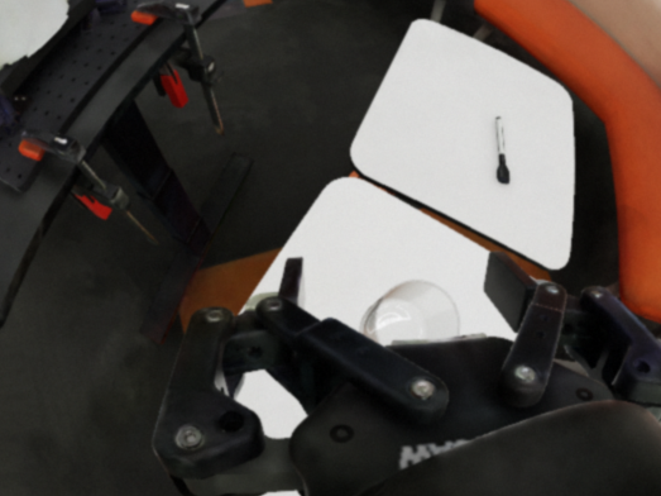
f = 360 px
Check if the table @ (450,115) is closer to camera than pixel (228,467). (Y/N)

N

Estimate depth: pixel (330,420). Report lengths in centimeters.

7.2 centimeters

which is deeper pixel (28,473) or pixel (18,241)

Pixel (28,473)

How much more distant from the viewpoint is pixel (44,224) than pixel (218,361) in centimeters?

18.4 centimeters

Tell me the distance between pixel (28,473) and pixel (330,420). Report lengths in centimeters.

139.1 centimeters

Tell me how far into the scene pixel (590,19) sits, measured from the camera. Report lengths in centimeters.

104.6 centimeters

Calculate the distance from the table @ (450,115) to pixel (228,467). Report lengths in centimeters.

53.6 centimeters

